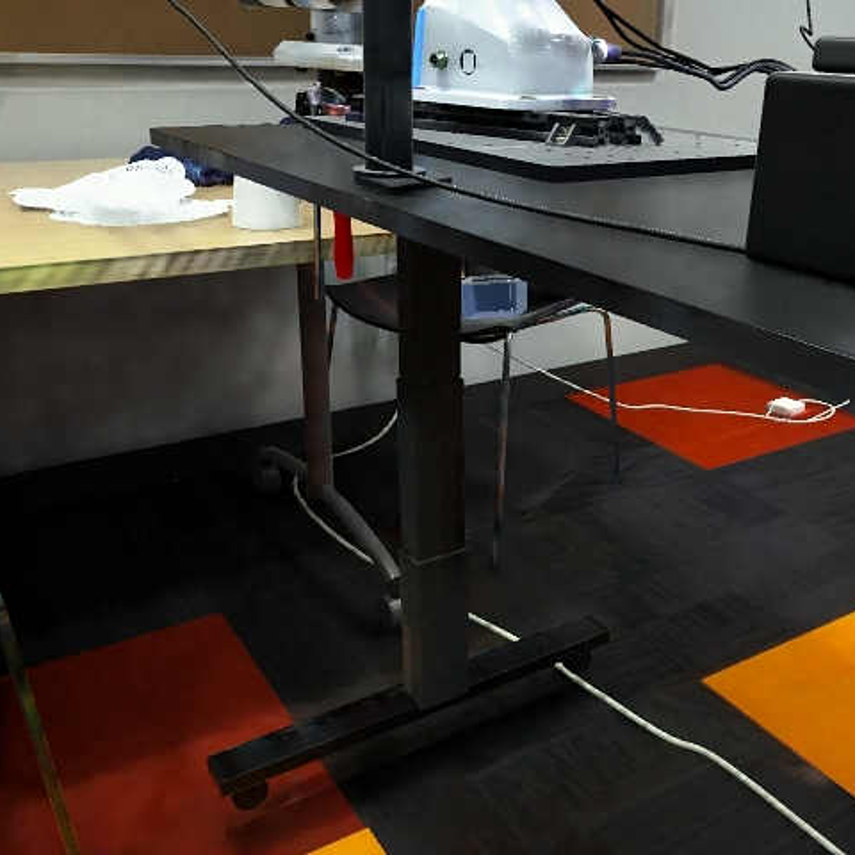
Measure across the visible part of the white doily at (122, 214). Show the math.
Physical span ≈ 23.9 cm
Edges: (57, 220), (227, 206)
Span in the image = √((227 − 57)² + (220 − 206)²) = 171 px
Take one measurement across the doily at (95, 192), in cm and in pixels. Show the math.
Physical span ≈ 23.4 cm
Edges: (30, 202), (187, 179)
Span in the image = √((187 − 30)² + (202 − 179)²) = 159 px
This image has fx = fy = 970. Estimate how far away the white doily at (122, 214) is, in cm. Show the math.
Depth = focal length × physical span / span in the image = 970 × 23.9 / 171 = 135.6 cm
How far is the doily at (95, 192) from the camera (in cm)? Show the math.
Depth = focal length × physical span / span in the image = 970 × 23.4 / 159 = 142.8 cm
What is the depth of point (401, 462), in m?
1.24
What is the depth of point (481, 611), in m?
1.80
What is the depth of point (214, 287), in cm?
218.6
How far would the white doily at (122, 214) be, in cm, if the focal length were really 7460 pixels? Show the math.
Depth = focal length × physical span / span in the image = 7460 × 23.9 / 171 = 1042.7 cm
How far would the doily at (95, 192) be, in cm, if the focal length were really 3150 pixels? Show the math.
Depth = focal length × physical span / span in the image = 3150 × 23.4 / 159 = 463.6 cm
